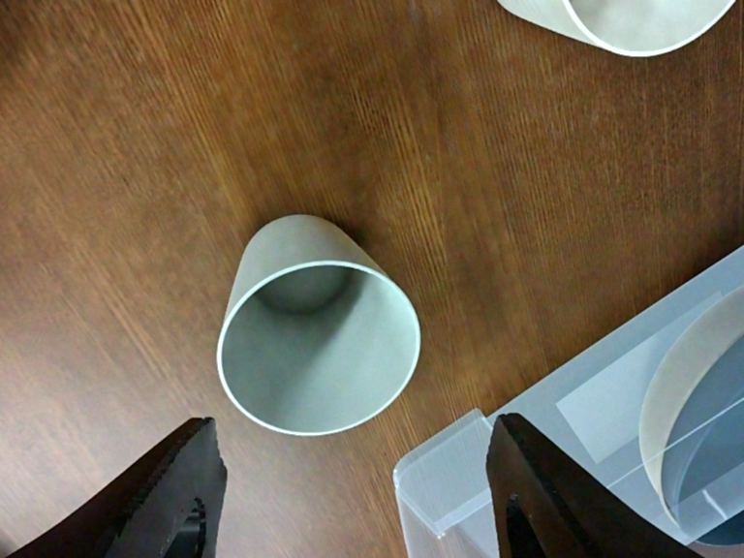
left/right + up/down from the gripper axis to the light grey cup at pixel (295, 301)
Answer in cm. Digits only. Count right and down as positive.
[-3.5, 7.7]
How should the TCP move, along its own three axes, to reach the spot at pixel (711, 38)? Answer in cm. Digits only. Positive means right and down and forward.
[17.5, -4.3, 23.3]
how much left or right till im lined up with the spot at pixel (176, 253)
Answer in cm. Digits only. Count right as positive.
-8.9
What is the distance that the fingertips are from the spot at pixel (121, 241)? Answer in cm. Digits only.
20.4
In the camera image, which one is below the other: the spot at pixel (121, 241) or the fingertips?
the fingertips
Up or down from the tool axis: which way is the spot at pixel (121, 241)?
down
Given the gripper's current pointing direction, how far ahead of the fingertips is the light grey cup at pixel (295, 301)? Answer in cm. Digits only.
17.9
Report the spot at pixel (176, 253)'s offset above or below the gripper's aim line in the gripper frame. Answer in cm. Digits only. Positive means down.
4.5
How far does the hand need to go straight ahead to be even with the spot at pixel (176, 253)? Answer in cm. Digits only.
17.1
